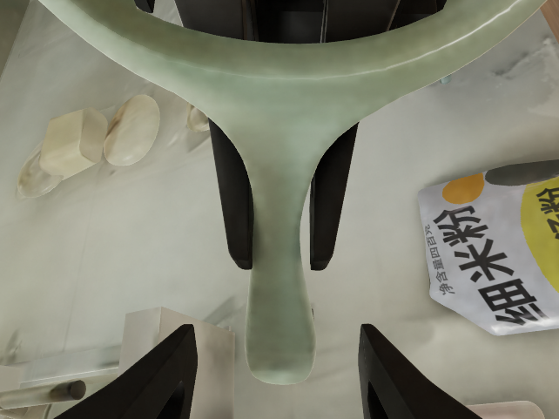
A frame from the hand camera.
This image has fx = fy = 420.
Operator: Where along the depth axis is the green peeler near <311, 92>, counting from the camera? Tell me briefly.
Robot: I'd estimate 2.2 inches.
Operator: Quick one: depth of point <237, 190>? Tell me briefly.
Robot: Close to 3.0 inches.
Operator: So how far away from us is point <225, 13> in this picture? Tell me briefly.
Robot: 2.9 inches, roughly.
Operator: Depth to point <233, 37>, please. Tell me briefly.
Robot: It's about 2.9 inches away.
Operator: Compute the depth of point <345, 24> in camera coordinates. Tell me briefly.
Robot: It's about 2.9 inches away.
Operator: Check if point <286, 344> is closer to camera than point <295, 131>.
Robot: No.
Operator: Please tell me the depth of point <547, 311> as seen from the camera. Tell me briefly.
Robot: I'd say 11.8 inches.
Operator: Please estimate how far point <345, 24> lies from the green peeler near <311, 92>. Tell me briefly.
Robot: Close to 1.0 inches.
